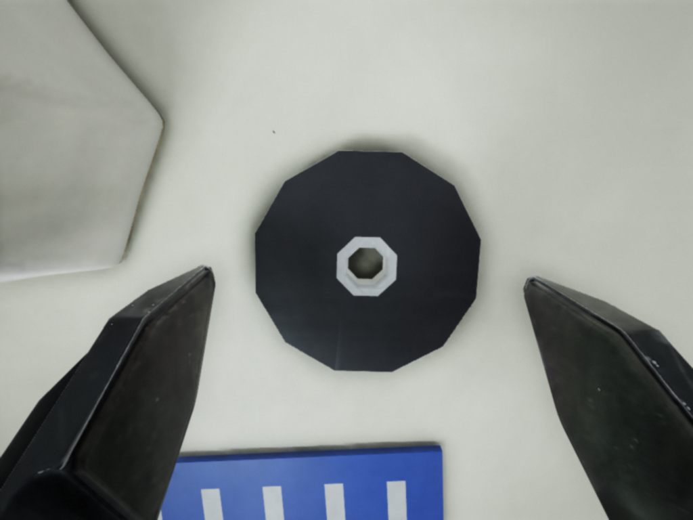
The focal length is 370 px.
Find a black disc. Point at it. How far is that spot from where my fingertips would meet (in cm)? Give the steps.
Where the fingertips would meet: pixel (365, 286), depth ≈ 9.5 cm
Black disc: pixel (447, 241), depth ≈ 9.9 cm
Ahead = object depth - fingertip depth = 9.9 - 9.5 = 0.4 cm
Right of the fingertips ≈ 2.2 cm
Down from the fingertips ≈ -1.2 cm
Distance = √(ahead² + right² + down²) = √(0.4² + 2.2² + (-1.2)²) = 2.5 cm
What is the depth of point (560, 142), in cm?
10.5
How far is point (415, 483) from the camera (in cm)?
11.9
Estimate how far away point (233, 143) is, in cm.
10.6
